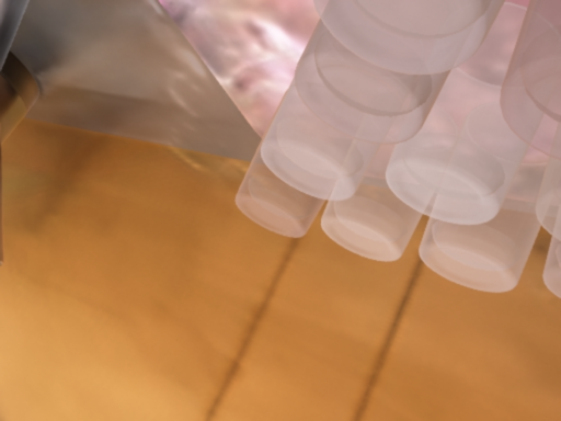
Is the point at (206,25) more than 25 centimetres from where the picture was taken? Yes or no? Answer: Yes
depth of the point at (245,25)
(in centimeters) Just the number. Answer: 36.7
Need depth of the point at (237,7) from the camera. (in centimeters) Just the number. Answer: 35.5
Checking: how far is the point at (176,15) from my camera right now in centimeters? Just the number. Answer: 37.1
Compute the depth of the point at (16,8) in camera coordinates. (in centimeters) Just the number. Answer: 33.8
I'd like the distance from the camera to the point at (1,60). (in centimeters) Just the number. Answer: 33.7
Give the depth of the point at (262,56) relative to the camera. (in centimeters) Just the number. Answer: 38.8
